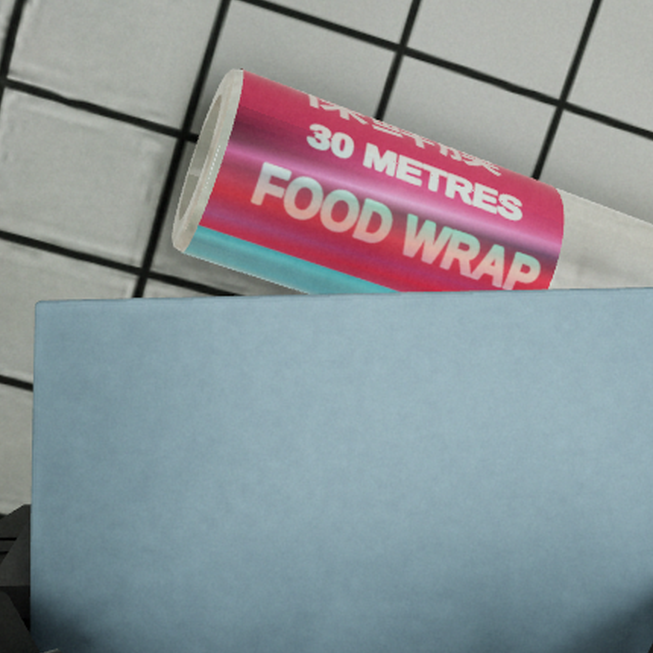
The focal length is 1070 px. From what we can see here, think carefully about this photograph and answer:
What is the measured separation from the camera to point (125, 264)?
28.4 centimetres

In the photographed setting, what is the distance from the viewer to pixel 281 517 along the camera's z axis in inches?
4.51

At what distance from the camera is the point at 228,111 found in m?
0.241

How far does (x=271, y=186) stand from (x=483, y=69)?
0.084 m

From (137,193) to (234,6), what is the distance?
5.4cm

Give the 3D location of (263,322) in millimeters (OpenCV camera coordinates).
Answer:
(-7, 0, 116)

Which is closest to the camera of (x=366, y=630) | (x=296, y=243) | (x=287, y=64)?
(x=366, y=630)

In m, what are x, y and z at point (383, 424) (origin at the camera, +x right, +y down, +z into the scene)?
(0.006, 0.011, 0.115)

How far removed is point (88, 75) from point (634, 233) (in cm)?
14.4

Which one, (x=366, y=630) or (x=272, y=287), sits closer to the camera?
(x=366, y=630)

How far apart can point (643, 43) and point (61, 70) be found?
0.159 m

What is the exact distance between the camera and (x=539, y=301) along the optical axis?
11.6cm

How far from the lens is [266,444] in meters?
0.115

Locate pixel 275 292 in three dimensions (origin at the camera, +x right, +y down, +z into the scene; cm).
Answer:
(-1.4, -0.9, 29.4)

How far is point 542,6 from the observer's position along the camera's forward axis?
293 mm

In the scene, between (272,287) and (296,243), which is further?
(272,287)

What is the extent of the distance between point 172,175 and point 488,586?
7.50 inches

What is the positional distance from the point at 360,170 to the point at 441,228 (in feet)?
0.077

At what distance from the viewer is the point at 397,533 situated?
11.4cm

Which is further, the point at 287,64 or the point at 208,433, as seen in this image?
the point at 287,64

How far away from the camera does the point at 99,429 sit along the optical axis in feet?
0.378

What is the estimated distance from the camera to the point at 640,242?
0.271 metres

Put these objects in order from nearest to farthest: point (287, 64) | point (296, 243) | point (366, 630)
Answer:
point (366, 630), point (296, 243), point (287, 64)
